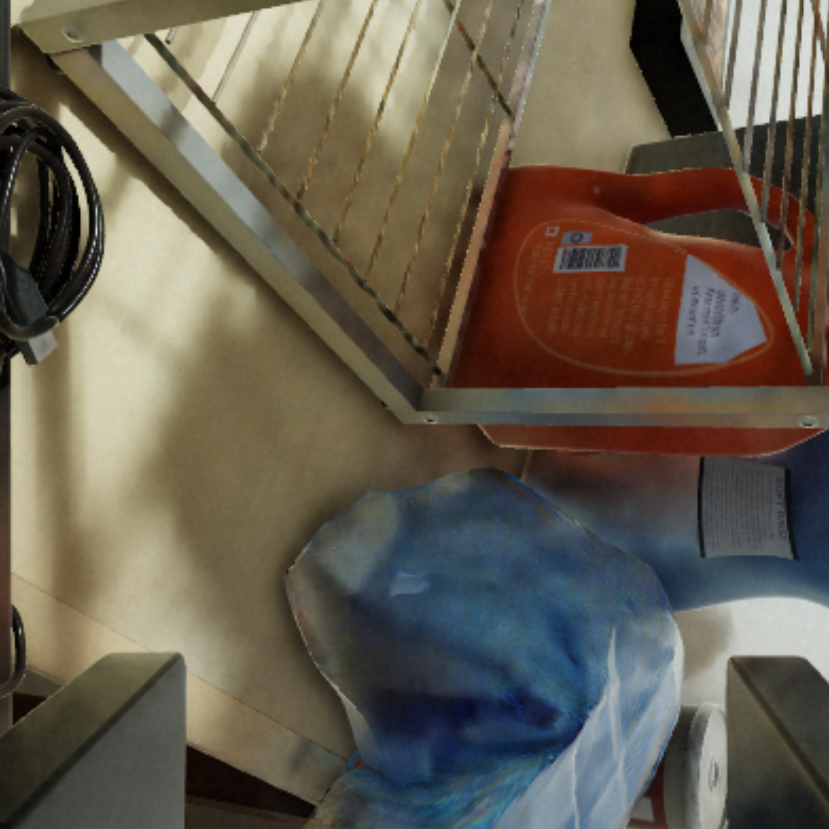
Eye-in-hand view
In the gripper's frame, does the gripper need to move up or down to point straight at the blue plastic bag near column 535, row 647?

down

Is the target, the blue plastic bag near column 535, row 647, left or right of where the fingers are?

right

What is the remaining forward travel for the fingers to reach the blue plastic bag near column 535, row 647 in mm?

393

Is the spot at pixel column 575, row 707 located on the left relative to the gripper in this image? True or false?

False

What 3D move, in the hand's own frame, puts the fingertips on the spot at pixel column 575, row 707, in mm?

40 right, 119 down and 371 forward

